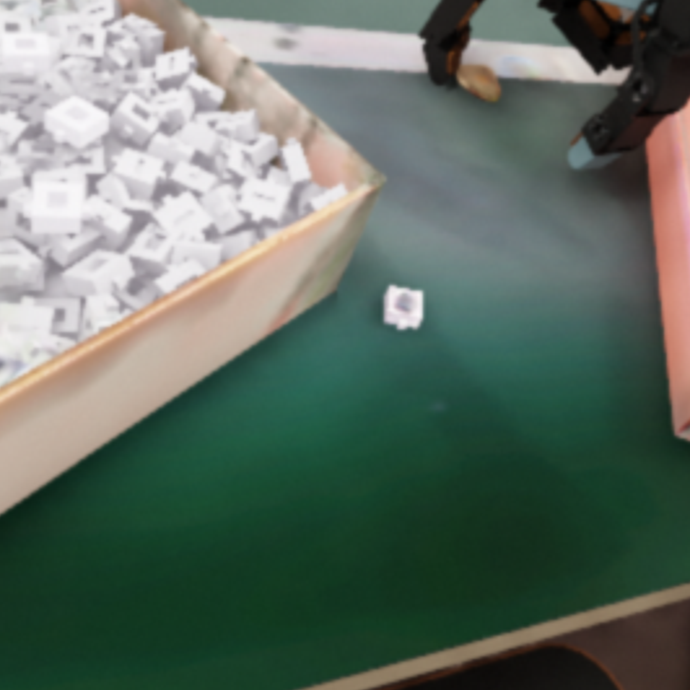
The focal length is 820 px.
(1) Point column 374, row 400 is how far from the camera? A rough figure will do.
Solution: Around 13 in
(2) Depth comparison between point column 569, row 136 and the cardboard box at column 177, row 333: which is farther?
Solution: Point column 569, row 136
(3) From this vantage point, how far off is point column 315, row 133? A rough figure will do.
Solution: Around 13 in
(4) Which one is closer up, point column 216, row 86 or point column 592, row 315?
Solution: Point column 216, row 86
(5) From where this photo was taken, how far away is point column 341, row 566? A rough figure will do.
Solution: Around 12 in
